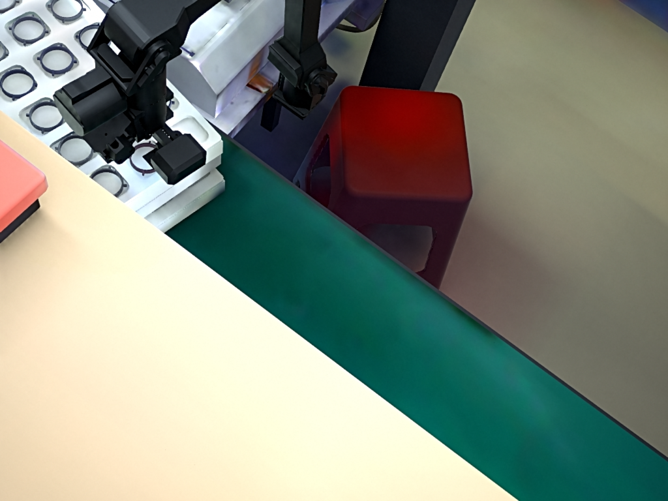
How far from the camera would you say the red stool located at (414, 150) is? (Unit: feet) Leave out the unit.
5.7
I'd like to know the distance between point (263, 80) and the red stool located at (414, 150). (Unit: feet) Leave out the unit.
1.2
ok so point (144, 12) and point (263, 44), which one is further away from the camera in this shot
point (263, 44)
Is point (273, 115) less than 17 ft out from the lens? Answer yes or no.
Yes
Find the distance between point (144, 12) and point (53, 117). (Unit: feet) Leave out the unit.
1.1
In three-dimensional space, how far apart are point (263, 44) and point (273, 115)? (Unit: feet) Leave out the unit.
2.2
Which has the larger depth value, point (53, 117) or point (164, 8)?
point (53, 117)
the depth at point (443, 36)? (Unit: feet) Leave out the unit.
5.7
